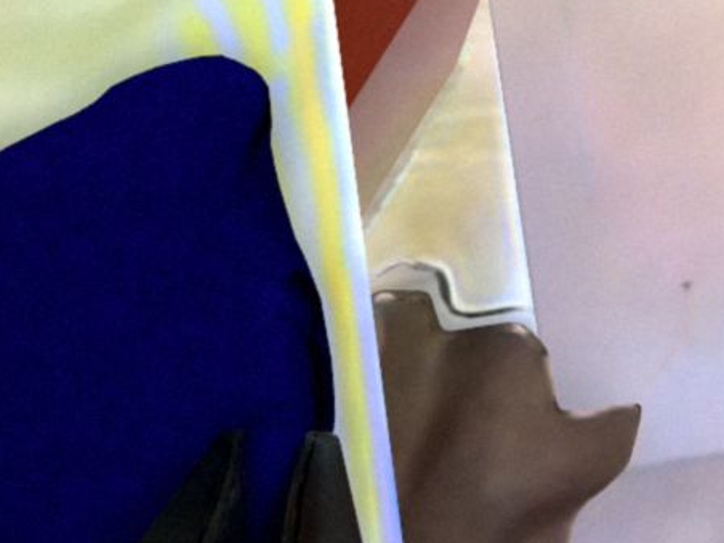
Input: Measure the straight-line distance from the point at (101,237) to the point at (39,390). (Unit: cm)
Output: 2.3 centimeters.
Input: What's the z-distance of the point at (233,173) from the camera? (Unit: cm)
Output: 12.0 centimeters.
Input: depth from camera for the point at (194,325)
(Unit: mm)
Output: 117 millimeters.
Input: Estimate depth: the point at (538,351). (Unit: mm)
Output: 467 millimeters.
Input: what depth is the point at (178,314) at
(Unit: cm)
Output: 11.7 centimeters.
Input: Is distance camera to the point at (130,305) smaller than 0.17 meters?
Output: Yes.
